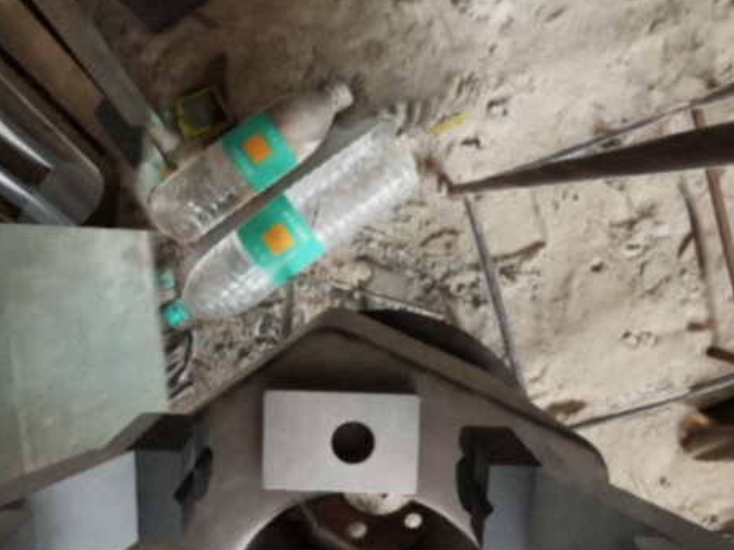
Input: What lateral and vertical jog brings the TCP onto the line toward the stool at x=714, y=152? (Unit: meters) Use signs: + is right and down.
Output: 0.125, -0.075
Input: The gripper must shift which way to line up with the bottle at x=229, y=159, left or right?
Output: left
Input: Lining up with the small yellow box at x=197, y=120 — what's the left/right and up/down move for the gripper? (Unit: meters) Count right and down as positive.
Output: -0.158, -0.169
Input: If the end effector wanted to touch the clear plastic water bottle at x=231, y=267, how should it shift along each of its own axes? (Unit: meters) Positive means right and down and forward.
Output: -0.109, -0.013, 0.294
Input: How should the TCP move, along its own three axes, to reach pixel x=480, y=402? (Unit: meters) Use signs: + is right and down and forward.
Output: 0.037, -0.006, 0.010
Input: distance camera the bottle at x=229, y=159
(Unit: meters)
Output: 0.377
